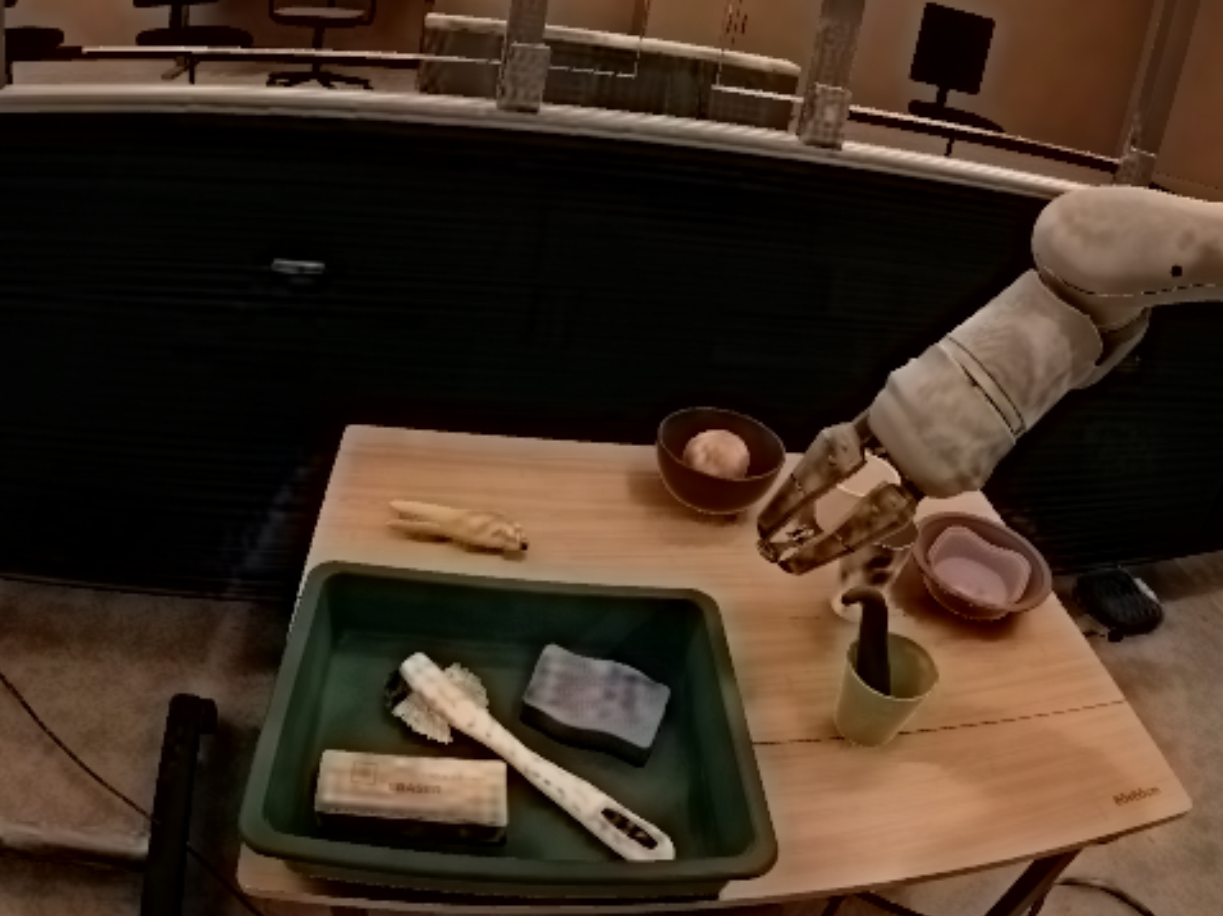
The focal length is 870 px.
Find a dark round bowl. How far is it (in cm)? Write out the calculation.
Position in the image: (761, 438)
Endpoints: (655, 450), (780, 471)
Apparent size = √((780 − 655)² + (471 − 450)²) = 127 px
Physical size ≈ 13.3 cm
Depth = focal length × physical size / apparent size = 870 × 13.3 / 127 = 91.1 cm
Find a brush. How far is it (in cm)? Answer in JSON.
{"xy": [443, 704], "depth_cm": 60.1}
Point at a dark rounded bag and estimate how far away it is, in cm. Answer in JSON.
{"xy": [1119, 602], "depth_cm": 150.0}
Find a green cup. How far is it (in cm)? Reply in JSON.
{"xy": [883, 717], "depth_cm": 62.8}
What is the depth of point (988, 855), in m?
0.56
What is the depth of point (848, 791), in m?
0.61
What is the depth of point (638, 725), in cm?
61.6
